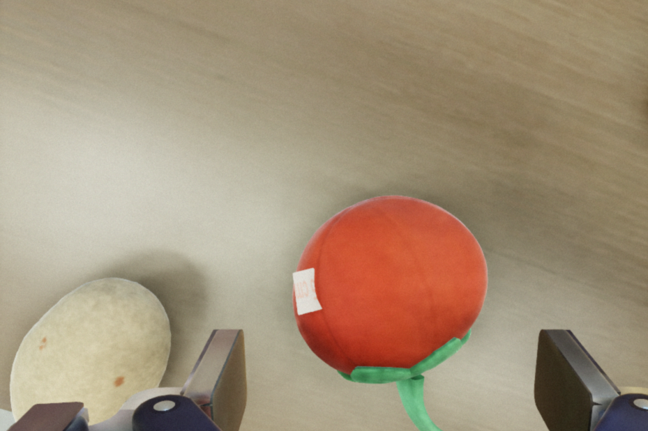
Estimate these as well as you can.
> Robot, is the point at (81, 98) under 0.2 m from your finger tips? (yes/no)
yes
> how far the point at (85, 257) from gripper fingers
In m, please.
0.10 m
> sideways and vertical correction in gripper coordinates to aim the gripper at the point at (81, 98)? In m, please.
left by 0.09 m and up by 0.07 m
